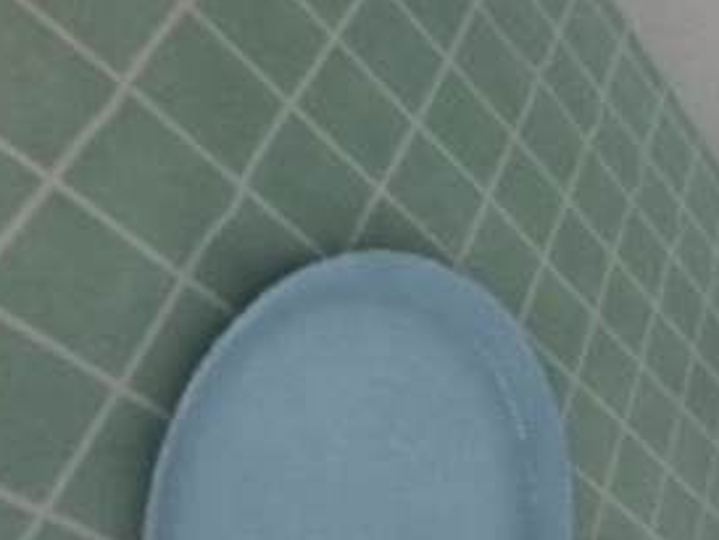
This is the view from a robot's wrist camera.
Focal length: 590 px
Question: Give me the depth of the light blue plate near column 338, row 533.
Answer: 7.5 in

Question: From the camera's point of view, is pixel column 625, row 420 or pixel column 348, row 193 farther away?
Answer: pixel column 625, row 420

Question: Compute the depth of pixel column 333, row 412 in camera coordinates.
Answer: 7.9 in

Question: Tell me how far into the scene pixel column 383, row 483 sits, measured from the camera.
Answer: 8.2 in

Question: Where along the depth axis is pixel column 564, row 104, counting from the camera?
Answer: 12.8 in

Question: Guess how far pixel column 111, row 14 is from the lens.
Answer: 7.1 in

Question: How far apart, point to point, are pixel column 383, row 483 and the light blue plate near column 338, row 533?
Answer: 1.0 in

